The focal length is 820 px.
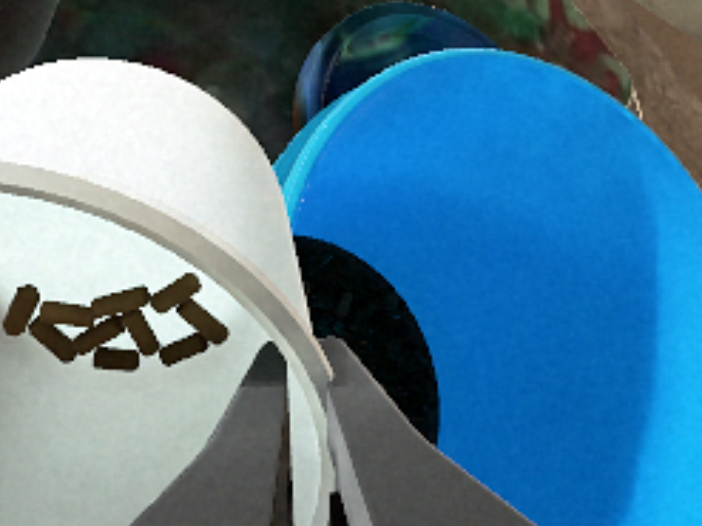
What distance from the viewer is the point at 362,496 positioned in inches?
2.77

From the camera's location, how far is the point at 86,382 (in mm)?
163

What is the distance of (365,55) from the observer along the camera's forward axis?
49.8cm

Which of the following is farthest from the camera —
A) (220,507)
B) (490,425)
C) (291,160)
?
(490,425)

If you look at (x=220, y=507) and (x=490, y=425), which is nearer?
(x=220, y=507)

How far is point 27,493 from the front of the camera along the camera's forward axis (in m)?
0.141

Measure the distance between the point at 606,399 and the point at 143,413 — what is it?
0.721 ft

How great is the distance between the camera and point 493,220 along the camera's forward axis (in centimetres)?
34.4

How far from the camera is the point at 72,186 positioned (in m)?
0.080

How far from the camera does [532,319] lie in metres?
0.358

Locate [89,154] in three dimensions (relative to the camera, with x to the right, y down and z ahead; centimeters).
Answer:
(-3.0, -1.2, 9.1)

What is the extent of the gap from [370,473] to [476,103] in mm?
221

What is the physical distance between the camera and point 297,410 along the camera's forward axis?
12.3 centimetres

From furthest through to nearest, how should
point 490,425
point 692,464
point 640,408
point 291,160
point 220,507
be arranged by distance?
point 490,425
point 640,408
point 692,464
point 291,160
point 220,507

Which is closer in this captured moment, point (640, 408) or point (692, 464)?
point (692, 464)

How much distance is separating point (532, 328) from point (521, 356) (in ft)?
0.051

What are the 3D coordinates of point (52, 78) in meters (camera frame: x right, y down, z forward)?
(-0.046, -0.028, 0.120)

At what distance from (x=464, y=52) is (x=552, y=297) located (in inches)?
5.39

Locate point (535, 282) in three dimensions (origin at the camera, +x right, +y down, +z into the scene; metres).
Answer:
(0.077, 0.008, 0.350)

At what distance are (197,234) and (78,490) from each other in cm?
8.0

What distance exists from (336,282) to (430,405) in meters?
0.074

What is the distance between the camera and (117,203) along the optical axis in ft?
0.267

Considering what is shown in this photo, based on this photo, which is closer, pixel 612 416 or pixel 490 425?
pixel 612 416
